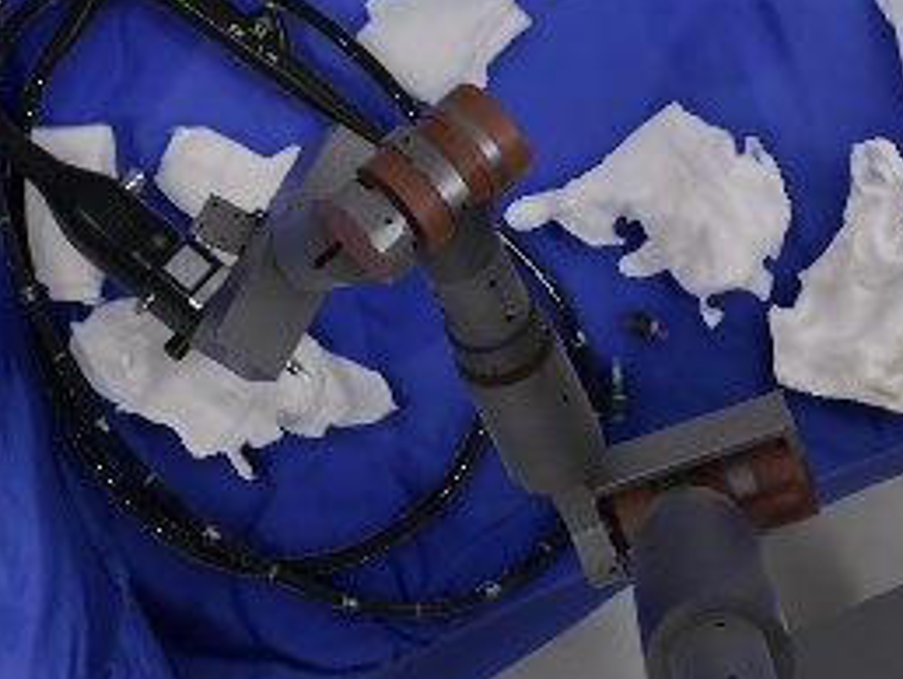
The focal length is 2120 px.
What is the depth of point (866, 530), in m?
2.29
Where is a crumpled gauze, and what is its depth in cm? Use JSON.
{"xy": [712, 218], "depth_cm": 150.1}
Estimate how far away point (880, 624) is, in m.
1.88
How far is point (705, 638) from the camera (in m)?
1.01
